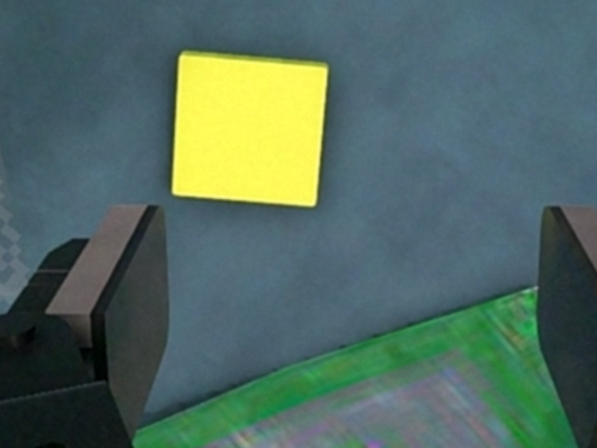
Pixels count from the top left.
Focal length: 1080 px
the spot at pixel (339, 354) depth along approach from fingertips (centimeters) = 11.2
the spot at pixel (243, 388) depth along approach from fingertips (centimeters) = 11.1
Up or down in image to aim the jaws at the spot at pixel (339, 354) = down
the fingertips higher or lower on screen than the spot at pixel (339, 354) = higher
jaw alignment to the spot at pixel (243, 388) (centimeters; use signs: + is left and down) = [2.8, 8.2]
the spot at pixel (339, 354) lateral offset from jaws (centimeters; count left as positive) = 0.3
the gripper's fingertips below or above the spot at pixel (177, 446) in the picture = above
